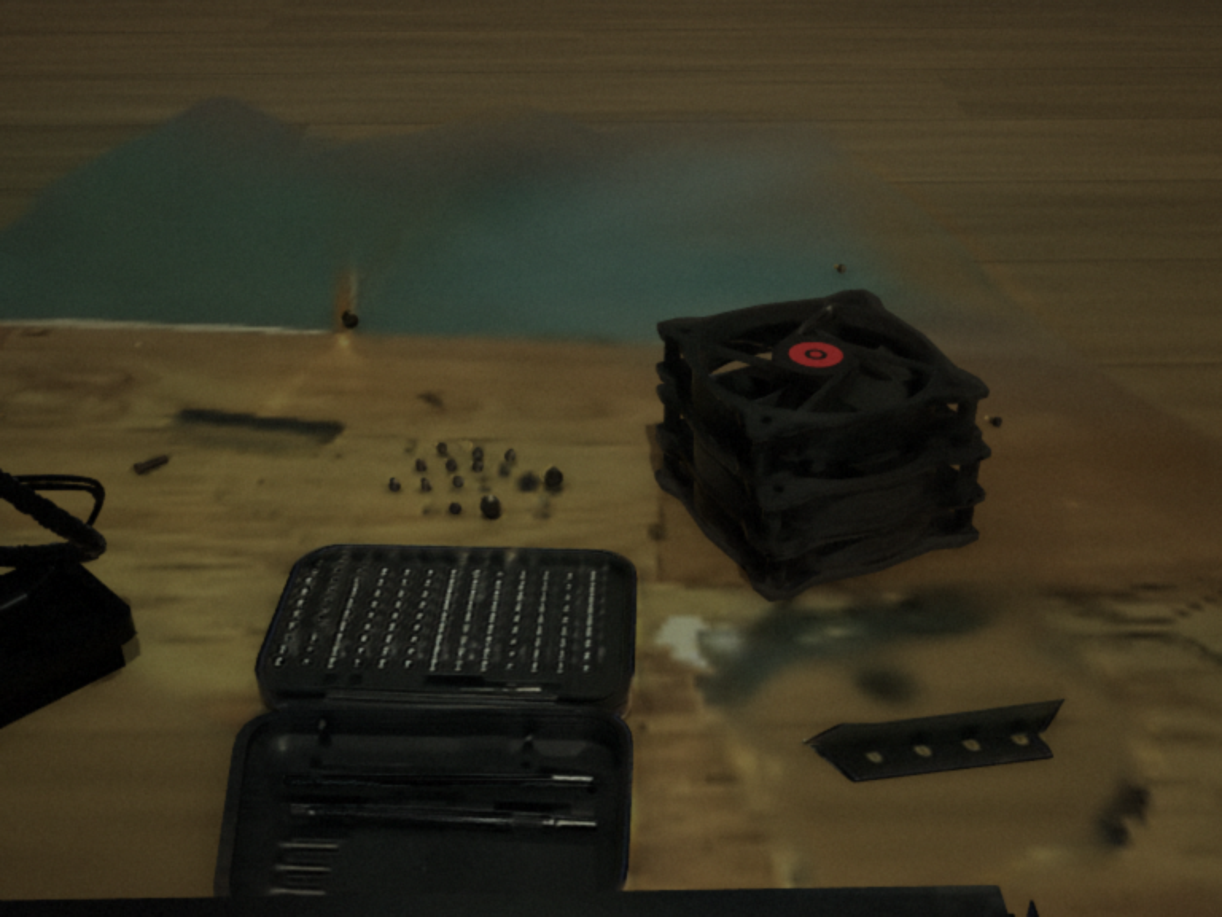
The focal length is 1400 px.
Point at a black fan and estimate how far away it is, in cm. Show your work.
Location: (809, 421)
Endpoints: (687, 407), (952, 363)
Size in the image = √((952 - 687)² + (407 - 363)²) = 269 px
Real size ≈ 12.7 cm
Depth = focal length × real size / size in the image = 1400 × 12.7 / 269 = 66.1 cm
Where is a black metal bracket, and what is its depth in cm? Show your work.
Location: (941, 753)
Endpoints: (819, 756), (1045, 731)
Size in the image = √((1045 - 819)² + (756 - 731)²) = 227 px
Real size ≈ 9.3 cm
Depth = focal length × real size / size in the image = 1400 × 9.3 / 227 = 57.4 cm
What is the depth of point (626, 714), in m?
0.567
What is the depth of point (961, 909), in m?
0.226
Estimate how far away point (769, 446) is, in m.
0.616
